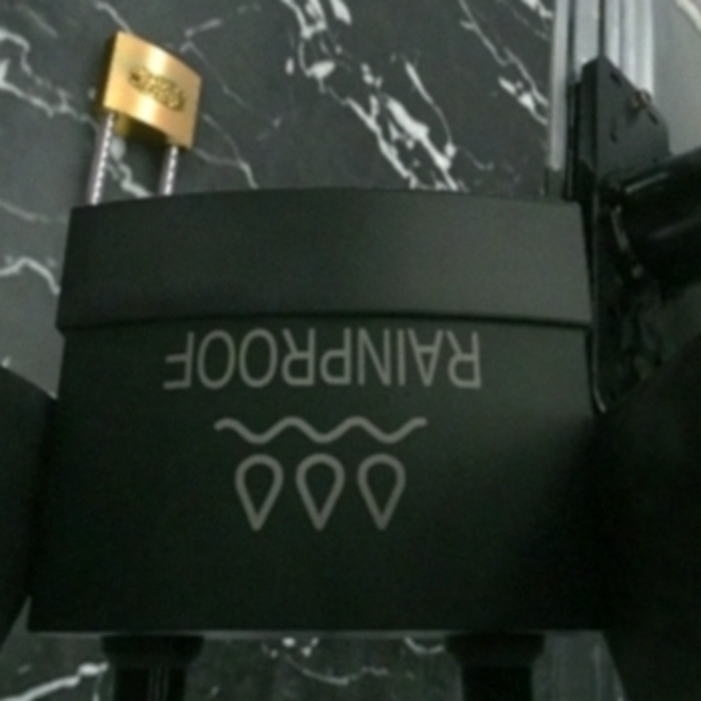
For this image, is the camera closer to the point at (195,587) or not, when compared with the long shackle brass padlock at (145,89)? Yes
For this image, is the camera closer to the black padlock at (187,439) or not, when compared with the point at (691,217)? Yes
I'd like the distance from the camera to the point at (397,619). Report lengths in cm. 8.5 cm
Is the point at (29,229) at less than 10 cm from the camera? No
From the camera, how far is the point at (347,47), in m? 0.342 m
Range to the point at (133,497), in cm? 9.0 cm
